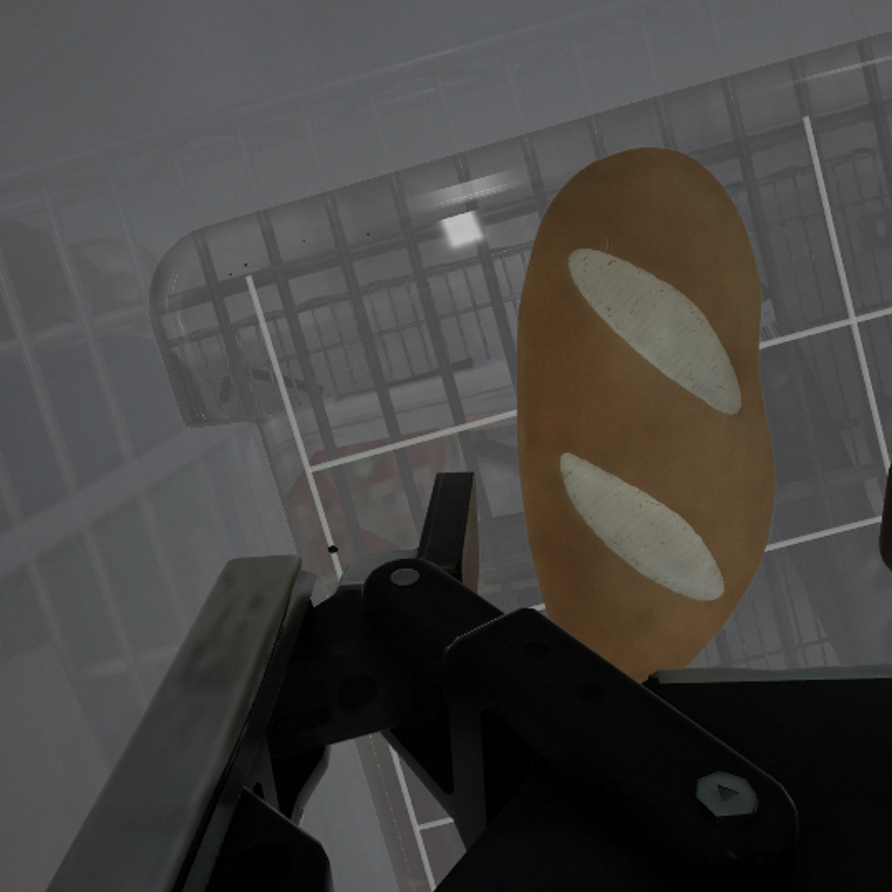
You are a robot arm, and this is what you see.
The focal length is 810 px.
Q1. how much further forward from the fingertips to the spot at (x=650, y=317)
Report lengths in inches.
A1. Around 0.9 in.

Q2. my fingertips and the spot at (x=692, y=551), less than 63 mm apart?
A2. Yep.

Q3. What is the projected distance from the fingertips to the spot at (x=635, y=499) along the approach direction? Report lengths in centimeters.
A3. Around 1.4 cm.

